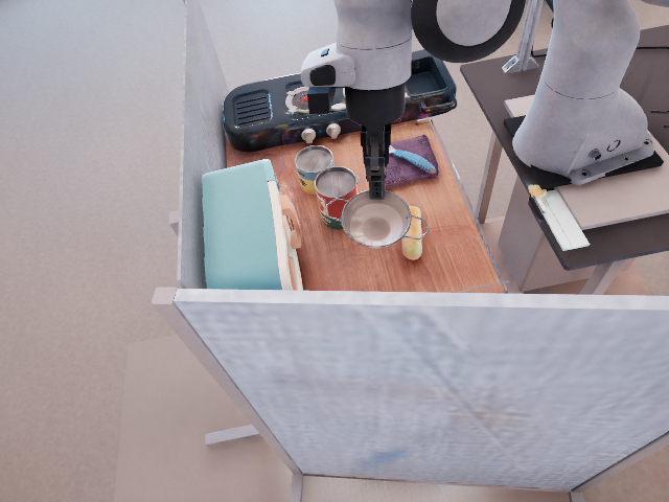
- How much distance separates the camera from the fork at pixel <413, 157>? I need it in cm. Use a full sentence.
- From the lens, the fork at pixel <413, 157> is about 83.3 cm away.
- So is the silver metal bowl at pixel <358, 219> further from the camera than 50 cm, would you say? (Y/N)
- Y
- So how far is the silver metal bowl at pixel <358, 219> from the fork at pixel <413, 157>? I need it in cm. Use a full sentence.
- The direct distance between the silver metal bowl at pixel <358, 219> and the fork at pixel <413, 157> works out to 19.9 cm.
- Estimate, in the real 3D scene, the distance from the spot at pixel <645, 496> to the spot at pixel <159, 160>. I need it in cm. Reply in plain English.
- Straight-line distance, the spot at pixel <645, 496> to the spot at pixel <159, 160>: 196.3 cm.
